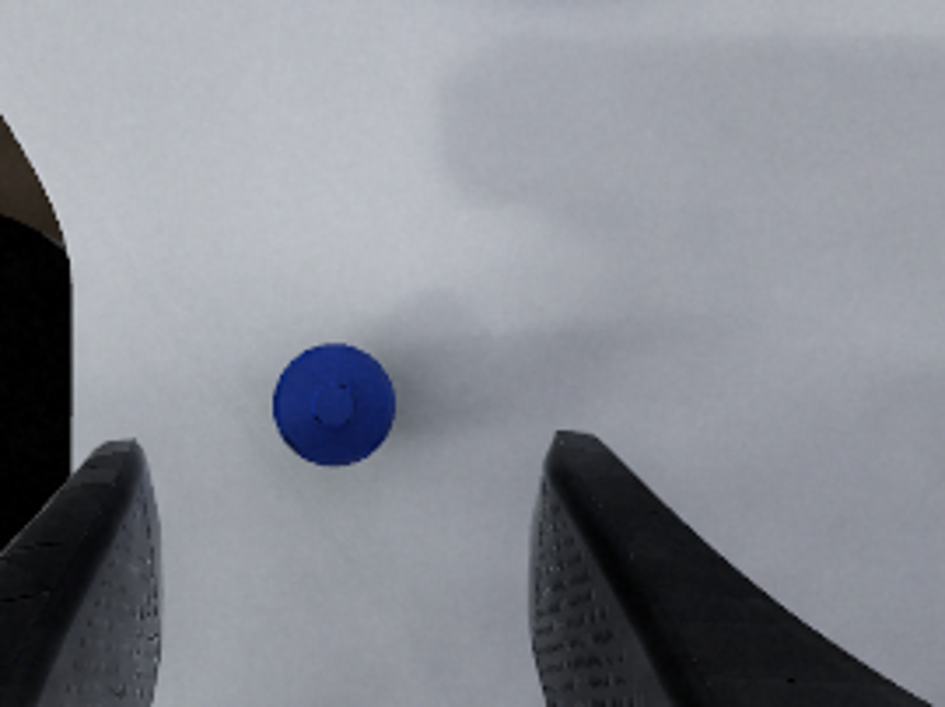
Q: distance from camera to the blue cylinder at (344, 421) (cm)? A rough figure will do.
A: 13
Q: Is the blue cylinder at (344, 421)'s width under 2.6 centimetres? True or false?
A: True
